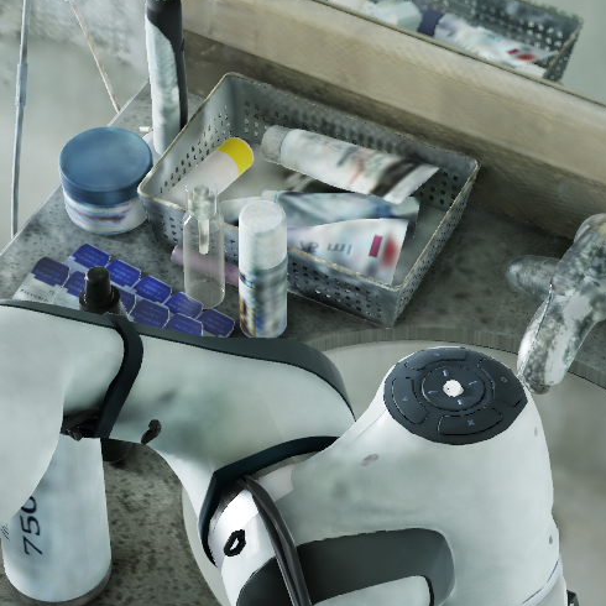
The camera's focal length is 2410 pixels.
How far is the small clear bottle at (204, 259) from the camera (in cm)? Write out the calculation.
Real size ≈ 2.9 cm
Endpoints: (184, 260), (223, 259)
Size in the image = √((223 − 184)² + (260 − 259)²) = 39 px
Distance from the camera = focal length × real size ÷ size in the image = 2410 × 2.9 ÷ 39 = 179.2 cm
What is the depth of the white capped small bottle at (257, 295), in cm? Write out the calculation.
Real size ≈ 3.5 cm
Endpoints: (239, 295), (286, 295)
Size in the image = 286 − 239 = 47 px
Distance from the camera = focal length × real size ÷ size in the image = 2410 × 3.5 ÷ 47 = 179.5 cm
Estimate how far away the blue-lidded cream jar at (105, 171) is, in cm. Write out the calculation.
Real size ≈ 8.6 cm
Endpoints: (105, 126), (105, 234)
Size in the image = 234 − 126 = 108 px
Distance from the camera = focal length × real size ÷ size in the image = 2410 × 8.6 ÷ 108 = 191.9 cm
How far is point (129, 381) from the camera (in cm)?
121.1
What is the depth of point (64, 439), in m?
1.512
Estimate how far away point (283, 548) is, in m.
1.168
